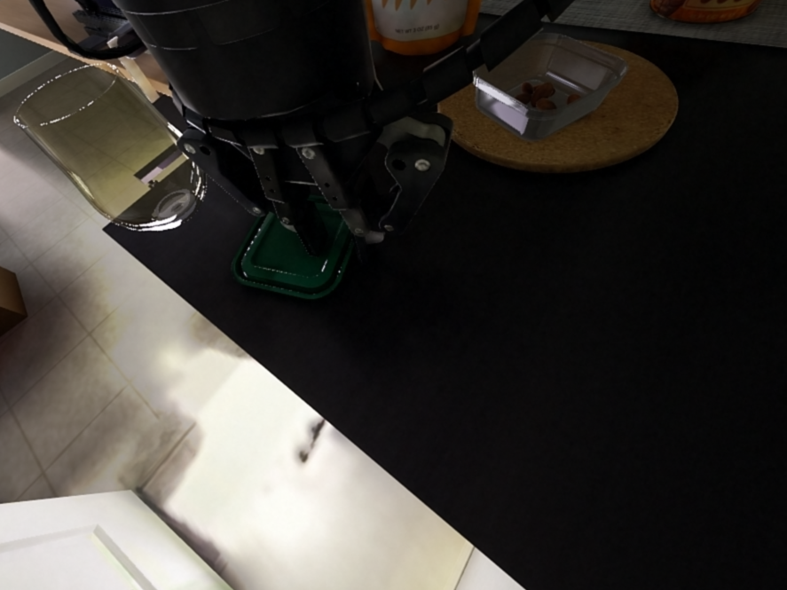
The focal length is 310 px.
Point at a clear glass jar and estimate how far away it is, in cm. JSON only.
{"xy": [83, 115], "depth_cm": 18.4}
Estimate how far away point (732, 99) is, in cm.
24.2
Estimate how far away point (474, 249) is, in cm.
21.4
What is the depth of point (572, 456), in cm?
14.8
